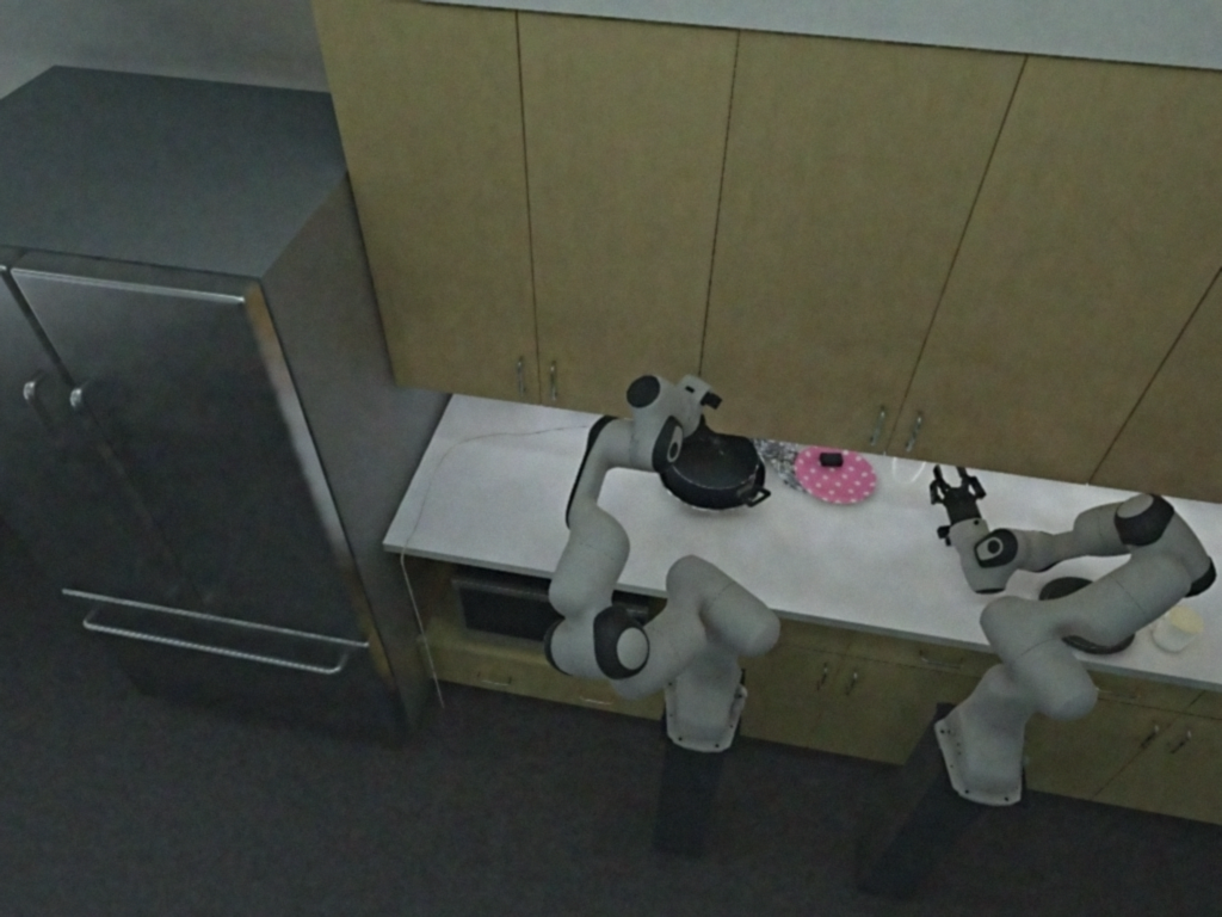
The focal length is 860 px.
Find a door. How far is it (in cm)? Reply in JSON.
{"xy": [627, 127], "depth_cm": 155.6}
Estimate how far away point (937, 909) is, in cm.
243.3
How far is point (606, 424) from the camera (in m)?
1.651
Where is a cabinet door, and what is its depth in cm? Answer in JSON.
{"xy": [837, 340], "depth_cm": 180.1}
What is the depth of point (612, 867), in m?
2.499
